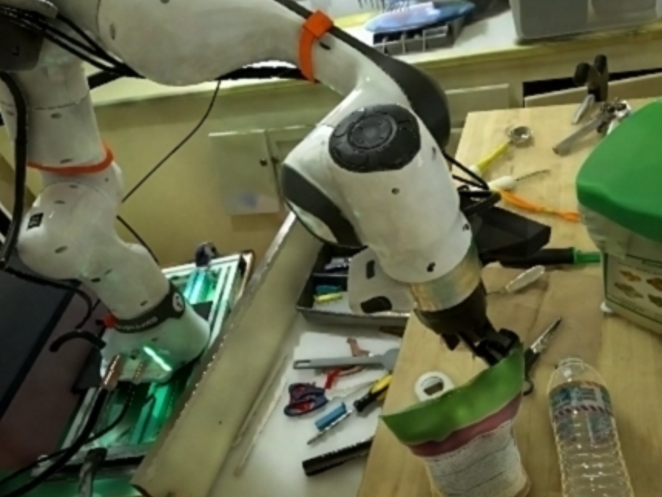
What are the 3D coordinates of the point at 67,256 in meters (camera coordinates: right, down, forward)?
(-0.364, 0.014, 0.751)

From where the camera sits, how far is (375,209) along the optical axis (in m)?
0.381

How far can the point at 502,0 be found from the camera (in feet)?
5.563

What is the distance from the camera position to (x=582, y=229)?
81.1cm

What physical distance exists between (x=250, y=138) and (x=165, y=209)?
0.670 metres

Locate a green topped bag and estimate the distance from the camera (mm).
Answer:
(469,449), 451 mm

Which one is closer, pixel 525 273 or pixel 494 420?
pixel 494 420

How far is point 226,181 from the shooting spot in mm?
2099

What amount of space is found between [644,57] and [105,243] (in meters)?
1.350

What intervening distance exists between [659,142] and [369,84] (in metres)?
0.336

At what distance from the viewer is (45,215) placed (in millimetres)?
754

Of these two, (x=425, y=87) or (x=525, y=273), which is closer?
(x=425, y=87)

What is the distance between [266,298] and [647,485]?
0.700 m

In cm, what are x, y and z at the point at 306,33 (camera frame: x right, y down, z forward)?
(-2.1, -20.1, 50.2)

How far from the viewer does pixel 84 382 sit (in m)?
1.042

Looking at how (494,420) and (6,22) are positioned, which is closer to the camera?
(494,420)

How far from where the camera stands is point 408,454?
61.0 cm

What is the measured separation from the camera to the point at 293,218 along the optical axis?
112.5 cm
